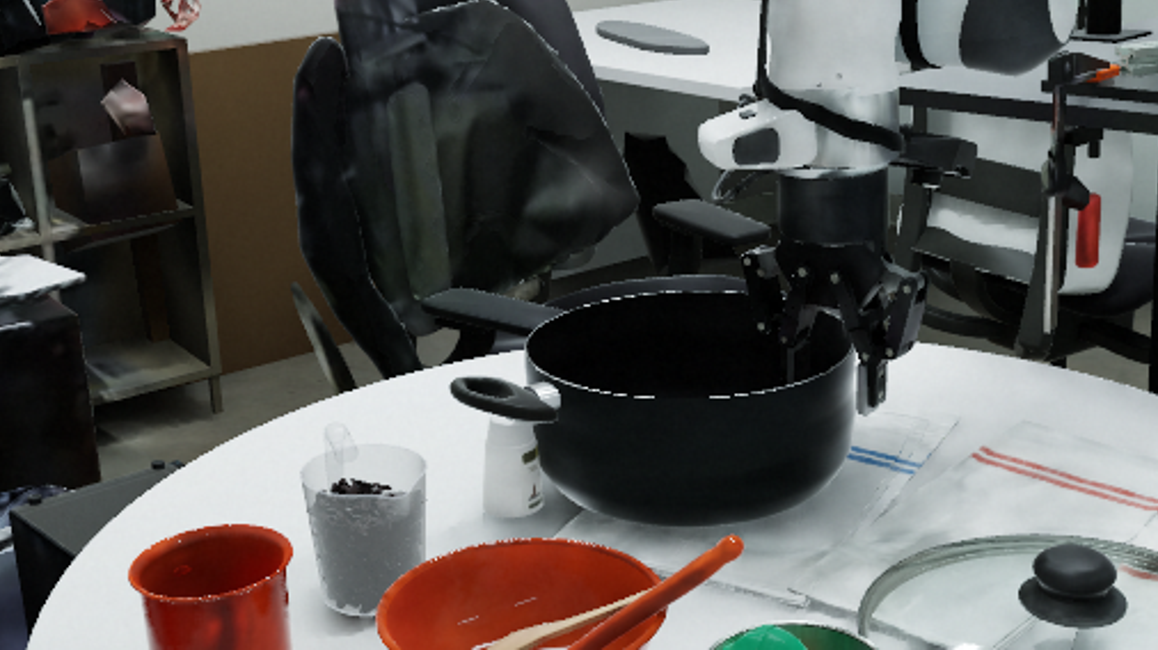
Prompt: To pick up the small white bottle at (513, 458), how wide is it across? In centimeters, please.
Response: 4.1 cm

